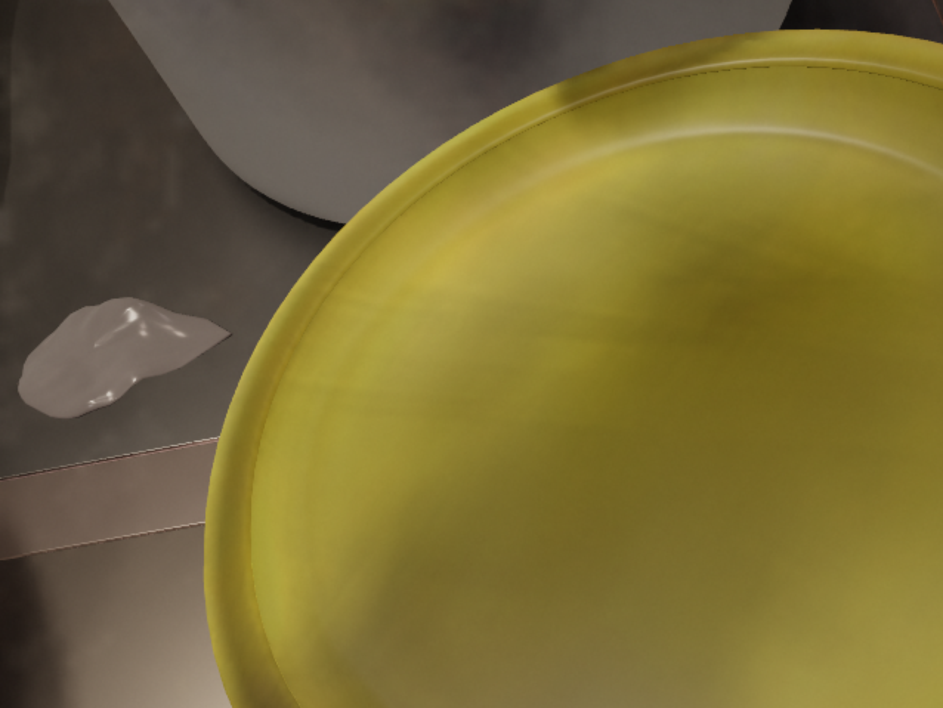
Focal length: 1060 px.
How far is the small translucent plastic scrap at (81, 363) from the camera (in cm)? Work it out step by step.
Physical size: about 7.7 cm
Opposite edges: (20, 396), (177, 313)
Apparent size = sqrt((177 - 20)^2 + (396 - 313)^2) = 178 px
Depth = focal length * physical size / apparent size = 1060 * 7.7 / 178 = 45.9 cm
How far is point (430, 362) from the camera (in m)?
0.303
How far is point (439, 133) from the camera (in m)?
0.430
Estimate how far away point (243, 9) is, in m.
0.387
